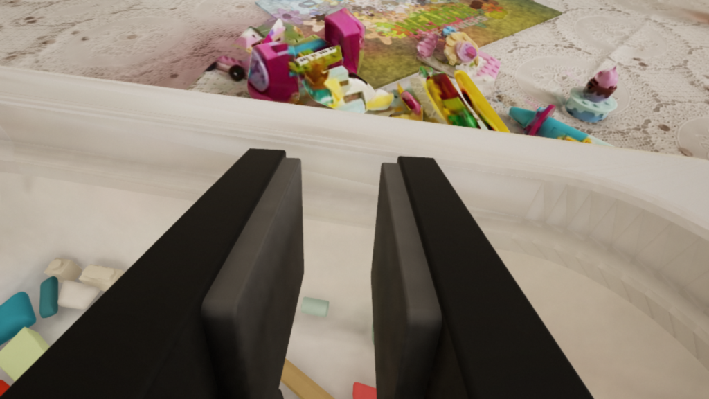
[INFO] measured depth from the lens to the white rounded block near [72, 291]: 145 mm.
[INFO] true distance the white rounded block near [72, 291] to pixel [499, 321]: 182 mm.
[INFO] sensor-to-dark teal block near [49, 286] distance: 144 mm.
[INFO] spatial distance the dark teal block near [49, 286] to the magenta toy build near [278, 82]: 154 mm.
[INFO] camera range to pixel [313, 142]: 95 mm.
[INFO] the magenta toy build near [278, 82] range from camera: 207 mm.
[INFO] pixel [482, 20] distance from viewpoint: 379 mm.
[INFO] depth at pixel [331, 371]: 135 mm.
